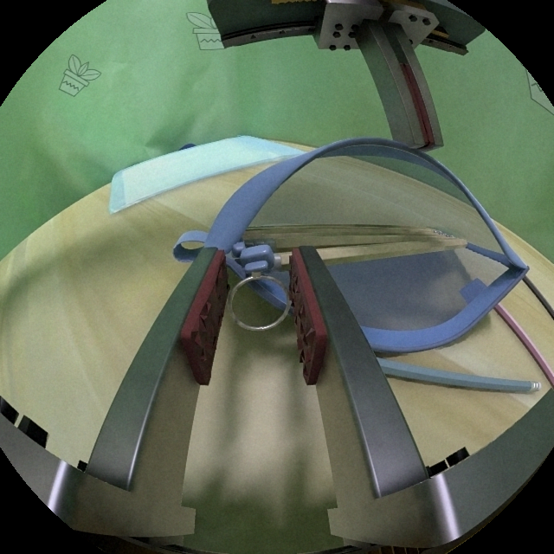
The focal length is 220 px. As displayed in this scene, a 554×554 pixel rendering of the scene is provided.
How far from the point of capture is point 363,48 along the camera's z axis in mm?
60

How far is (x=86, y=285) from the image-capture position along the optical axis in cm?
13.8

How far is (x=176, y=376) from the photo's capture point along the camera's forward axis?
3.2 centimetres

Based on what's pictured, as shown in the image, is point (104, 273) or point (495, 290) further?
point (104, 273)

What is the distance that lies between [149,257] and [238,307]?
93mm

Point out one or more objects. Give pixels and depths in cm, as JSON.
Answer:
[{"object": "blue-grey pencil", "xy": [495, 383], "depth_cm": 7.7}, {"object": "light blue folder", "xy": [170, 173], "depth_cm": 29.2}, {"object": "pink pencil", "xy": [501, 311], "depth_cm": 11.6}]

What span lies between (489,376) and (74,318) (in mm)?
289

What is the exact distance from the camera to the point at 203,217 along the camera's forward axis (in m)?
0.200

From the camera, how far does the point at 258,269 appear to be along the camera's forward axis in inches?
2.76

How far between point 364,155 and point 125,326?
160 mm

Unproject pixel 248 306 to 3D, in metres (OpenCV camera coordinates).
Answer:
(-0.016, 0.017, 0.130)

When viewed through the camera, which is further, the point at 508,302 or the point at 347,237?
the point at 508,302

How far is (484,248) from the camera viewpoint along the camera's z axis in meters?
0.127

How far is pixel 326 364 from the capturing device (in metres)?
0.037

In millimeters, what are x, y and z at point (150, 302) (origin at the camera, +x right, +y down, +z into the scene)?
(-83, 17, 129)

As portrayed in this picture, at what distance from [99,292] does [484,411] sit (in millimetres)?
272

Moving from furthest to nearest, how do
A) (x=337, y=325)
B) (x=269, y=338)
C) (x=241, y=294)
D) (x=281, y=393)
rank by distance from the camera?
(x=241, y=294)
(x=269, y=338)
(x=281, y=393)
(x=337, y=325)

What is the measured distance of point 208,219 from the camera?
198mm
